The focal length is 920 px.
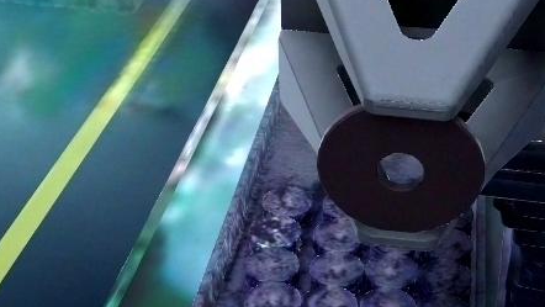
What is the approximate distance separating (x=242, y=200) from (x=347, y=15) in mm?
387

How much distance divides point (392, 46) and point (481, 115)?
0.163 feet

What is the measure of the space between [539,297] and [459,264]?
0.244 ft

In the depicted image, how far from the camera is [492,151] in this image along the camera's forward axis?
0.186 metres

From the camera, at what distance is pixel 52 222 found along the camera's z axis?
1.789 meters

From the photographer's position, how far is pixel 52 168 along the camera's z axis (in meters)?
1.934

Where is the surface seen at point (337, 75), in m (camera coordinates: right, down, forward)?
(0.015, -0.018, 0.211)

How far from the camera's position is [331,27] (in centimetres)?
16.7

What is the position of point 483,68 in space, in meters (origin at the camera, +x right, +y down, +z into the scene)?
(0.036, -0.015, 0.155)

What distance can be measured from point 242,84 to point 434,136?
1.859 ft

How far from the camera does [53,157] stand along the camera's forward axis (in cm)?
197.1

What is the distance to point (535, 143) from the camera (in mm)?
330

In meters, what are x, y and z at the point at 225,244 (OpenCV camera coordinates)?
(-0.025, 0.050, 0.507)

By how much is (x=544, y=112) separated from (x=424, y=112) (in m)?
0.083

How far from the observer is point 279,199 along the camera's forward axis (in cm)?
54.1

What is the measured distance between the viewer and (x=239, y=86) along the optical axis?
2.336 feet

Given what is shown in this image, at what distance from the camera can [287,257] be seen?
1.632 feet
